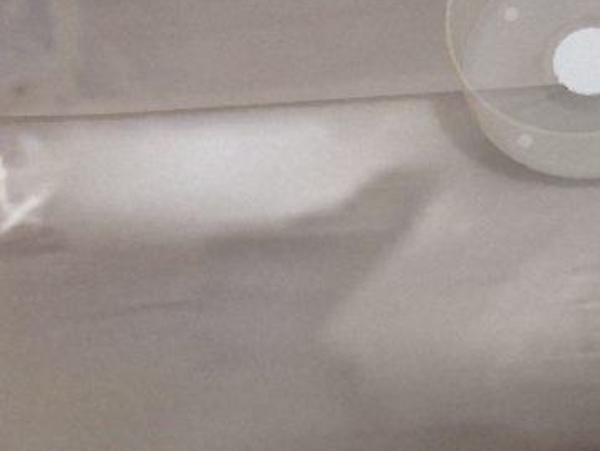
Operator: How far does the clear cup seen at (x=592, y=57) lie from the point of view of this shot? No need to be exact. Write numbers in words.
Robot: Nine inches.
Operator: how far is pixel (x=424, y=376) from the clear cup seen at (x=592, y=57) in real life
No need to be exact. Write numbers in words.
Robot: Two inches.
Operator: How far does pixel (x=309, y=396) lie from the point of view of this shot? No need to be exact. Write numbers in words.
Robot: Nine inches.
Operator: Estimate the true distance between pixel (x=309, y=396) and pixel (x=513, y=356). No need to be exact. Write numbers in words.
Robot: One inch.
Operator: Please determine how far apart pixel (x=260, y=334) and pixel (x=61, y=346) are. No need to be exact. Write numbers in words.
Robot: One inch.
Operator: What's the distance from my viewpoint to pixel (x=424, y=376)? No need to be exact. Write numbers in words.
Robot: Nine inches.
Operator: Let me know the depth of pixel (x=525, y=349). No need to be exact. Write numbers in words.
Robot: Nine inches.
